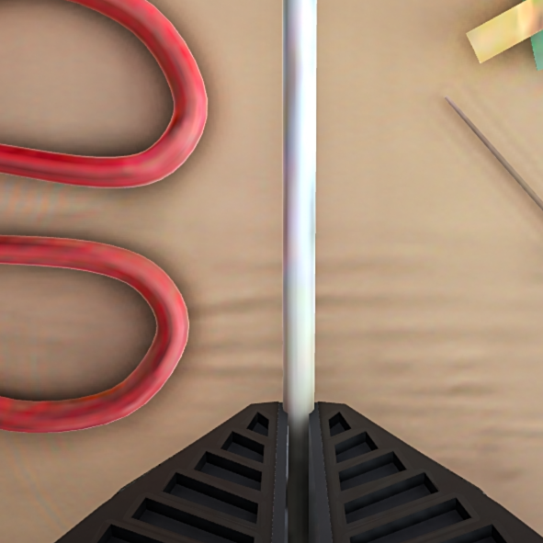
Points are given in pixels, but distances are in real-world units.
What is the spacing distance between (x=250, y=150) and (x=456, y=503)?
92mm

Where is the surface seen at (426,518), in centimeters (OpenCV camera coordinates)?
(1.4, 2.3, 7.7)

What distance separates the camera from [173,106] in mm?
154

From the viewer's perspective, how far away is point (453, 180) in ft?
0.513

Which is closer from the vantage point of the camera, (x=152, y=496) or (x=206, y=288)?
(x=152, y=496)

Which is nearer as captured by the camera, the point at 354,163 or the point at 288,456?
the point at 288,456

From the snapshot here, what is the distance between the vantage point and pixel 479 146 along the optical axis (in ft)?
0.509

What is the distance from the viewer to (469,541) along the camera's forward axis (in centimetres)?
7.3

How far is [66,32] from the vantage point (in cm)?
15.2

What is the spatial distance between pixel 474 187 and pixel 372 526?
0.316 ft

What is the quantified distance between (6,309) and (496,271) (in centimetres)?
9.6

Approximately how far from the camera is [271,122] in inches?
6.09

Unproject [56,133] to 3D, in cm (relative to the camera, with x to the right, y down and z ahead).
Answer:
(-4.1, -2.6, 15.5)

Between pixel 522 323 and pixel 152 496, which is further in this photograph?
pixel 522 323

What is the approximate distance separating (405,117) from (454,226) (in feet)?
0.076

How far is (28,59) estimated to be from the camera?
0.501 feet

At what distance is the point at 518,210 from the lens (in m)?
0.158
